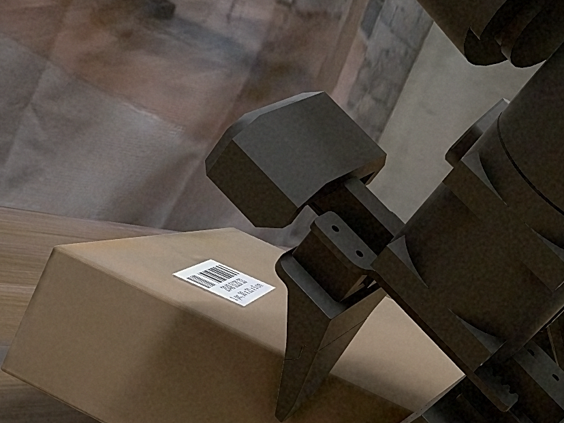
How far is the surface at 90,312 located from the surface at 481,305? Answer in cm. approx 18.5cm
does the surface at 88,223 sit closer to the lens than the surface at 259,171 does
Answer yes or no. No
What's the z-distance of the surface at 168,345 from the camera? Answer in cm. 52.4cm from the camera.
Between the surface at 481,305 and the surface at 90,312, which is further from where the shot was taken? That would be the surface at 90,312.
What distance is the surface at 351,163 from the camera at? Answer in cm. I'd estimate 45.8cm.
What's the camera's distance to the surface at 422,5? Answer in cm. The camera is 42.7cm from the surface at 422,5.
